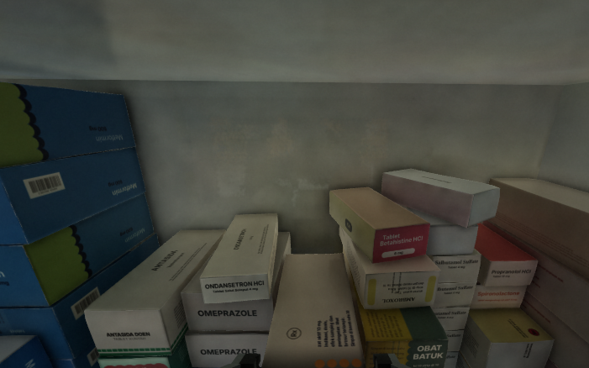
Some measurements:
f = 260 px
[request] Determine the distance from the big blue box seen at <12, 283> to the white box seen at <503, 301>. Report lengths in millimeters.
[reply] approx 501 millimeters
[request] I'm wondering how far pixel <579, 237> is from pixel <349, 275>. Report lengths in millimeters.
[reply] 237 millimeters or so.
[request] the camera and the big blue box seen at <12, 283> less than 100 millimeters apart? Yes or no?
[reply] No
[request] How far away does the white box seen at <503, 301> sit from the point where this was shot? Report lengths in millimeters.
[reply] Estimated at 266 millimeters.
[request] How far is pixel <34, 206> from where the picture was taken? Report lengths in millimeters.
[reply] 251 millimeters or so.
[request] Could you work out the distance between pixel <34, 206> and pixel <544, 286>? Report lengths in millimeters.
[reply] Roughly 501 millimeters.
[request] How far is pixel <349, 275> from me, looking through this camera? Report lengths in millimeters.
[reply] I'd estimate 302 millimeters.
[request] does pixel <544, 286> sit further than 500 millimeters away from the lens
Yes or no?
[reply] No
